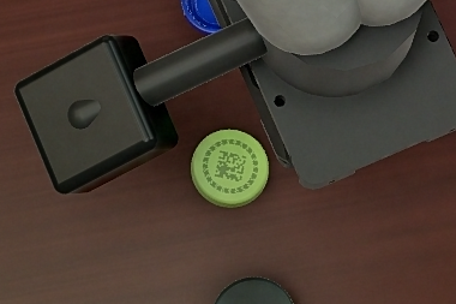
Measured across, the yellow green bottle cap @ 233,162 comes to 3.1 centimeters.
